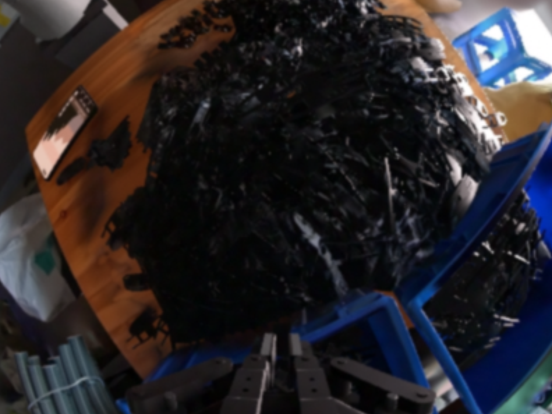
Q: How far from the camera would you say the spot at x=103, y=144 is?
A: 33.6 centimetres
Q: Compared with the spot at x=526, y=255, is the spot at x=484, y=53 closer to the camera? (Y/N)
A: N
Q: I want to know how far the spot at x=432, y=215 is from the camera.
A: 24.8 centimetres
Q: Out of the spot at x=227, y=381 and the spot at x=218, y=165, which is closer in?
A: the spot at x=227, y=381
